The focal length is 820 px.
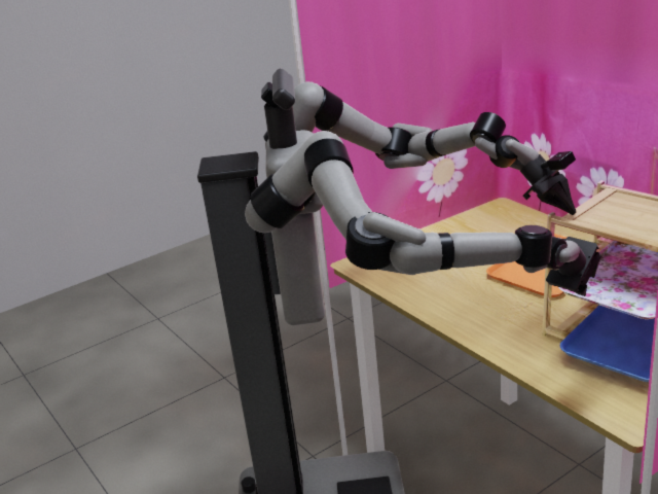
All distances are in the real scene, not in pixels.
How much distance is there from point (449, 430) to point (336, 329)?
30.77 inches

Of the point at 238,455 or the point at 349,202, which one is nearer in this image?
the point at 349,202

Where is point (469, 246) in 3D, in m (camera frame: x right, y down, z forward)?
(0.239, -0.001, 1.399)

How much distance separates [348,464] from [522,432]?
0.670m

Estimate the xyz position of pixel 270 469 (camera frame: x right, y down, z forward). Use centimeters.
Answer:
(-14.8, 56.9, 209.7)

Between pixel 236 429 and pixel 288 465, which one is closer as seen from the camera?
pixel 288 465

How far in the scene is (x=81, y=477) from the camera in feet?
8.993

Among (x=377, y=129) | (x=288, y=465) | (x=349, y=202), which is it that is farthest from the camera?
(x=288, y=465)

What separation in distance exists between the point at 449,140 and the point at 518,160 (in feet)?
0.553

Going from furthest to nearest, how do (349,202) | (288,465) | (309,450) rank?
(309,450) → (288,465) → (349,202)

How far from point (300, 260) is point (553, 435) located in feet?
4.373

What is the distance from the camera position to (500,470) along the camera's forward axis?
2.570 m

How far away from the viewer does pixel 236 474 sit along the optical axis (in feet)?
8.773

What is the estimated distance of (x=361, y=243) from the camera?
4.552ft

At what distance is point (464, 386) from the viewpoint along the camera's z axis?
9.737 ft

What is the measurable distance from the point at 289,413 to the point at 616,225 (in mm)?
892

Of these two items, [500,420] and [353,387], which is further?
[353,387]

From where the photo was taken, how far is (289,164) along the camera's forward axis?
63.34 inches

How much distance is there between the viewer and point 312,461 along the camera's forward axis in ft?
7.942

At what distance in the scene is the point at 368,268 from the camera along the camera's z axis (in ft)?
4.660

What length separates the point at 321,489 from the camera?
2.313 meters

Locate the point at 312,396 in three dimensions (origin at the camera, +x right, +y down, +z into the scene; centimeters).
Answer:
(-6.2, 54.8, 300.4)

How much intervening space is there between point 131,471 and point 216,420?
0.350 metres
